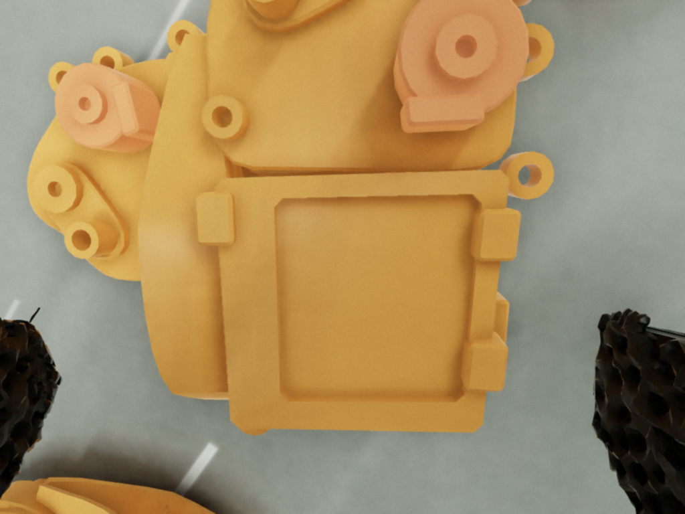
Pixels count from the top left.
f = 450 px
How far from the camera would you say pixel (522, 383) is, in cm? Approximately 13.0cm.
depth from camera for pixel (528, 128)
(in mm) Depth: 120mm.
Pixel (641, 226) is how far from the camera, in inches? About 4.7in from the camera.
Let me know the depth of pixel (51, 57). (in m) Somewhere near 0.135m.
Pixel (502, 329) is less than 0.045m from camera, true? nope
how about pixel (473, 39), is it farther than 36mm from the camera yep
